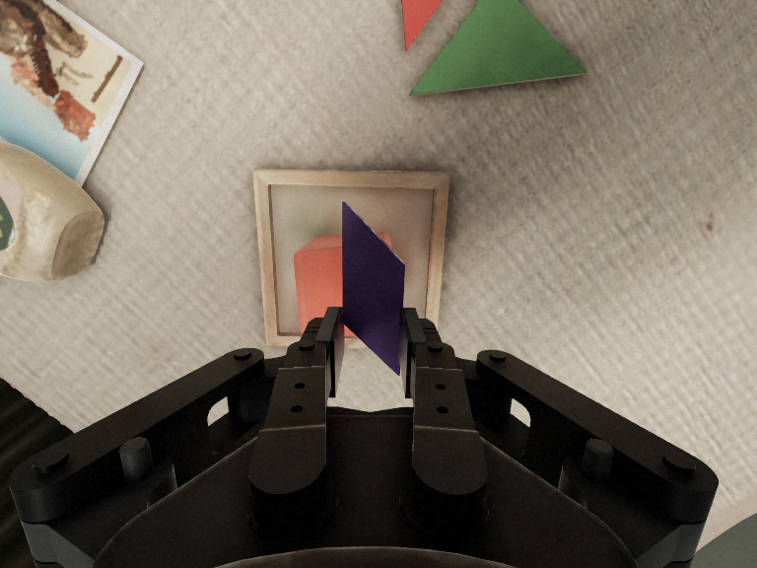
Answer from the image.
What distance lies between the green large triangle at x=516, y=45 and the tips of the gripper? Roughly is fine.

18 centimeters

